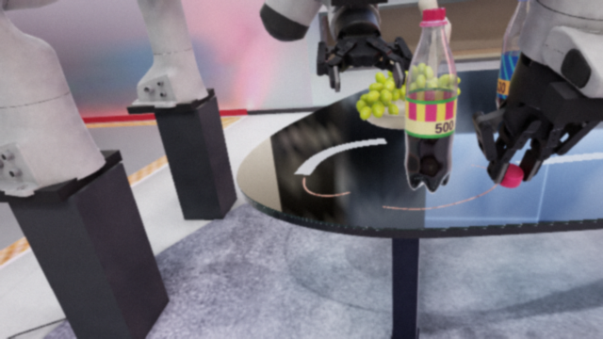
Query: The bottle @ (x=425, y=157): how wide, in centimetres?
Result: 6.2 centimeters
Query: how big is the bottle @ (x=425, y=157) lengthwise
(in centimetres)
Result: 23.2 centimeters
